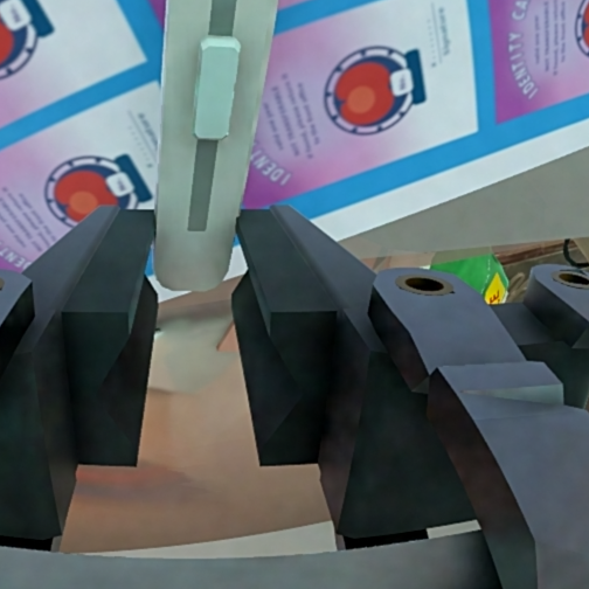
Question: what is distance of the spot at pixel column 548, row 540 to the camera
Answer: Approximately 2.1 centimetres

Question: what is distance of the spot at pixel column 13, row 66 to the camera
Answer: Approximately 10.9 centimetres

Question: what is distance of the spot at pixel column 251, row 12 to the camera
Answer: Approximately 7.1 centimetres

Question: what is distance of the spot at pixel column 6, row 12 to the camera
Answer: Approximately 9.9 centimetres

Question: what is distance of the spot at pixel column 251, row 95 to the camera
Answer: Approximately 8.2 centimetres

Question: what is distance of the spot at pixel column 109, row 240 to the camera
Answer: Approximately 8.2 centimetres

